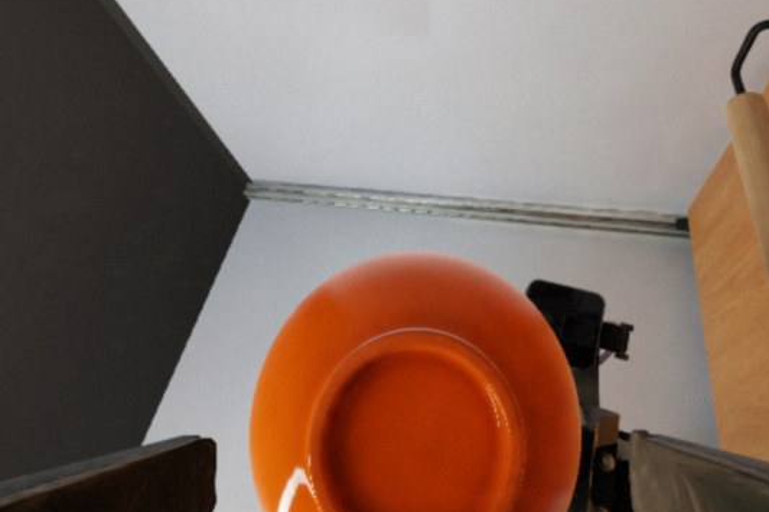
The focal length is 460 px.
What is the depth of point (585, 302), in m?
0.246
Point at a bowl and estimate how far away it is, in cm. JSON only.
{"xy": [396, 465], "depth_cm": 11.6}
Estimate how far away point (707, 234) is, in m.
0.774
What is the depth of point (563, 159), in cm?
83.9
